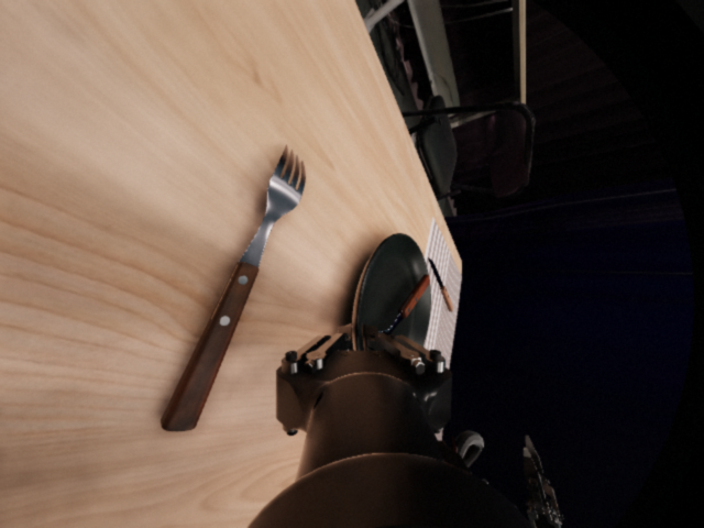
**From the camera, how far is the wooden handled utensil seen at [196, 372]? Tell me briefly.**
12.4 cm or so.

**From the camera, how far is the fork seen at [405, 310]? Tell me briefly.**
28.4 cm or so.

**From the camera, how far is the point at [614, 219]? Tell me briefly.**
105.7 cm or so.

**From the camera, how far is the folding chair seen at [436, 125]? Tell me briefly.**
95.8 cm or so.

